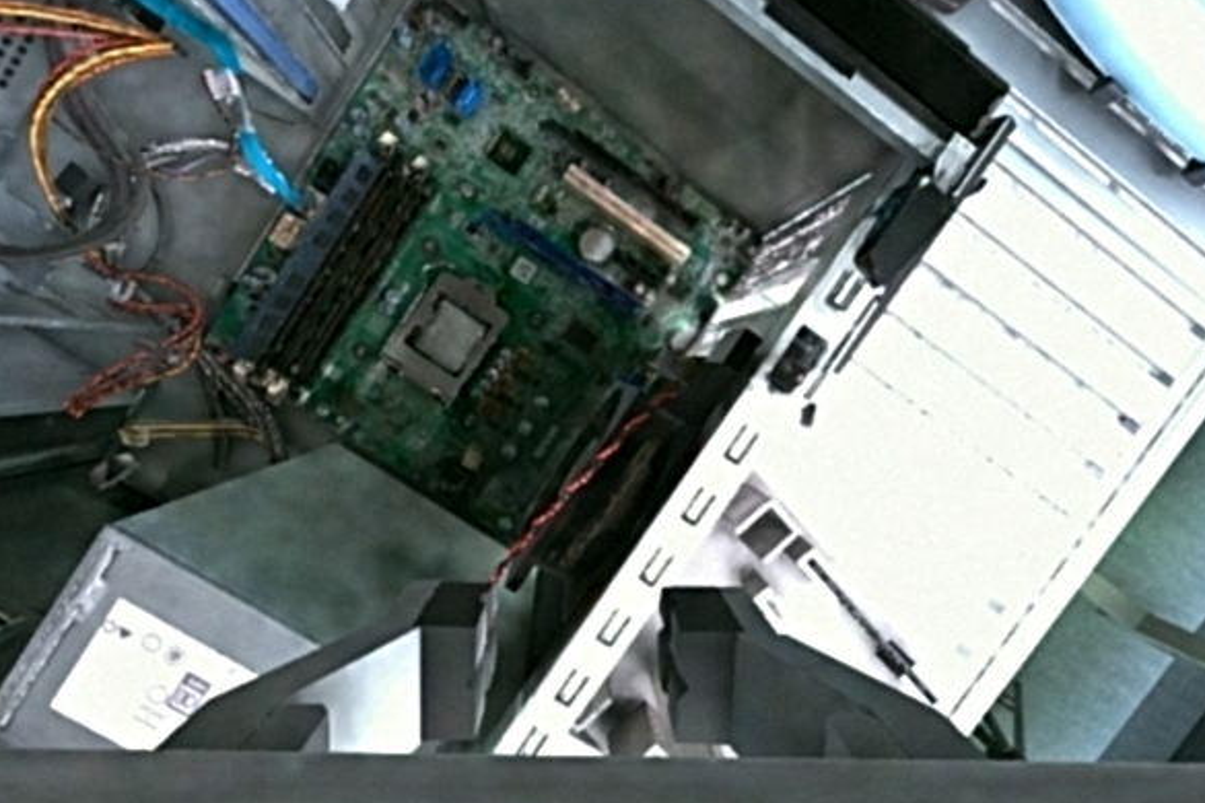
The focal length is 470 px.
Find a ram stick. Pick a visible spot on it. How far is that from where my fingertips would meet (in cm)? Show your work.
Where the fingertips would meet: at (577, 619), depth ≈ 8.8 cm
Ram stick: at (351, 194), depth ≈ 25.4 cm
Ahead = object depth - fingertip depth = 25.4 - 8.8 = 16.6 cm
Right of the fingertips ≈ -12.7 cm
Down from the fingertips ≈ -15.2 cm
Distance = √(ahead² + right² + down²) = √(16.6² + (-12.7)² + (-15.2)²) = 25.8 cm
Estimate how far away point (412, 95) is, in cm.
27.0
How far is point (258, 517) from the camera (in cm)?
18.8
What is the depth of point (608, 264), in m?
0.28
